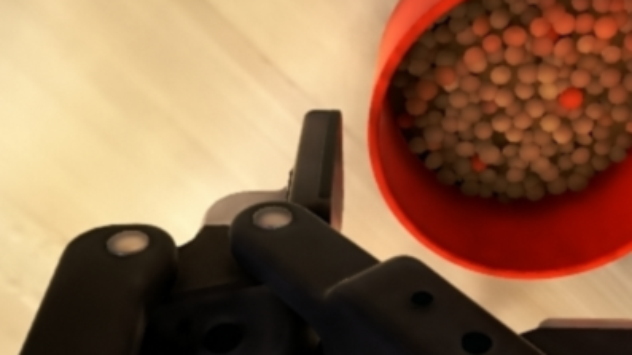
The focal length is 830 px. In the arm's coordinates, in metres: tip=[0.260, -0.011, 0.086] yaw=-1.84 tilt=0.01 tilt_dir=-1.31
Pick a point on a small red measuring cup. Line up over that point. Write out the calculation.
Small red measuring cup: at (492, 169)
Spot straight below the gripper: (535, 78)
Offset right in the picture ~ -0.007 m
Offset up in the picture ~ -0.026 m
Picture right, in the arm's axes = (cos(yaw), sin(yaw)) = (cos(-1.84), sin(-1.84)) = (-0.266, -0.964)
Picture up, in the arm's axes = (-sin(yaw), cos(yaw)) = (0.964, -0.266)
Move = offset right * picture right + offset up * picture up = -0.007 * (-0.266, -0.964) + (-0.026) * (0.964, -0.266) = (-0.023, 0.014) m
New position = tip + move = (0.260, -0.011) + (-0.023, 0.014) = (0.237, 0.003) m
Distance to move = sqrt((-0.023)**2 + 0.014**2) = 0.027 m
Lined up before the move (within 0.02 m)? 0.027 >= 0.02, so no
